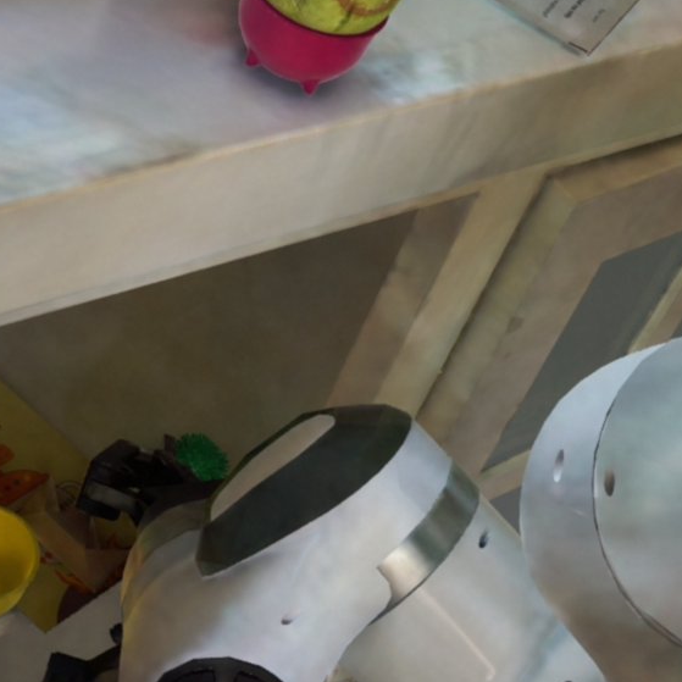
sensor-to-small brown faceted ornament at pixel x=75, y=550 distance ... 123.3 cm
Euclidean distance the point at x=290, y=43 to the small brown faceted ornament at pixel x=75, y=550 ... 40.0 cm
depth of the point at x=513, y=12 ... 104.3 cm
distance between the point at x=513, y=12 and the point at x=649, y=553 ... 36.4 cm
the point at x=290, y=43 camera range ... 92.5 cm
